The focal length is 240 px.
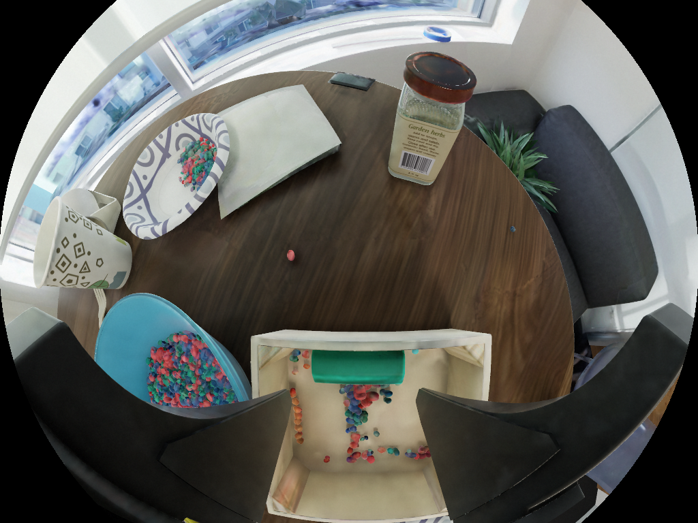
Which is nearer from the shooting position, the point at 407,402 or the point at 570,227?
the point at 407,402

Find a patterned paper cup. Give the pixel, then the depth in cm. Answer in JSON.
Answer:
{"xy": [76, 251], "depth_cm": 11.7}

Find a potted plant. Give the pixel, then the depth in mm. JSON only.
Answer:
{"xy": [526, 173], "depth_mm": 648}

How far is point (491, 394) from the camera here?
157 millimetres

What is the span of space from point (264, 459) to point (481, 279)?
191 mm

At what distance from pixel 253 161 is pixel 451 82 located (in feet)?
0.600

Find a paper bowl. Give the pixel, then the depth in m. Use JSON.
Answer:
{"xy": [148, 186], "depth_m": 0.206}

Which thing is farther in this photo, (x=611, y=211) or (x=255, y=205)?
(x=611, y=211)

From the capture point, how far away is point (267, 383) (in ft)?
0.407

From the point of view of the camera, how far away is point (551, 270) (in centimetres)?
17.6

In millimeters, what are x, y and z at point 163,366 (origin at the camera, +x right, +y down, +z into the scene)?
(-169, 95, 160)

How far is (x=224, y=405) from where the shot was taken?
0.061 m

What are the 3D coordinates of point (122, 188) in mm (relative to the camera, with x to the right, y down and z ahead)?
(-327, -106, 227)

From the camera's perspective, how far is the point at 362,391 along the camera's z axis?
156 mm

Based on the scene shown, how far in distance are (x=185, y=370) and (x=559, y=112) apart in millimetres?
1323

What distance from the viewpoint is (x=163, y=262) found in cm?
19.7

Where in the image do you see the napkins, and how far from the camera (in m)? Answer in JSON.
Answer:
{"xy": [268, 131], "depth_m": 0.210}

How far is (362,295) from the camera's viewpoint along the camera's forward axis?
181mm

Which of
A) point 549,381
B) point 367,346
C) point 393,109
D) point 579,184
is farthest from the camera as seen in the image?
point 579,184

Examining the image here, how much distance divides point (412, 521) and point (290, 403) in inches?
6.06

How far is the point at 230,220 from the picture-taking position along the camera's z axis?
20.1 centimetres
